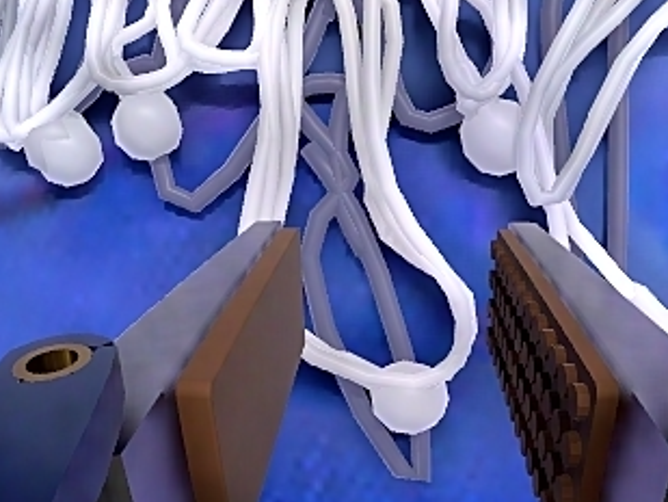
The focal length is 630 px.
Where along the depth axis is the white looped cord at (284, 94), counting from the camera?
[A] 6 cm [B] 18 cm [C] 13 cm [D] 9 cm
[C]
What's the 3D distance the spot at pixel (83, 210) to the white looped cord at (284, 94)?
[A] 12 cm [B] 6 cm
[B]
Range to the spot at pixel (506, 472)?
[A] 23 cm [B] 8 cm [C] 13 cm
[C]
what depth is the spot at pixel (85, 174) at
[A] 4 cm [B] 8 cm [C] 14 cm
[C]
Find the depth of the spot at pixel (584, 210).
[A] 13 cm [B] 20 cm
[A]
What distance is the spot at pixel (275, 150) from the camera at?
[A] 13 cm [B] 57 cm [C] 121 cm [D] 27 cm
[A]
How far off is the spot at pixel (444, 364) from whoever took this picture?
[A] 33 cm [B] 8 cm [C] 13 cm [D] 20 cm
[C]
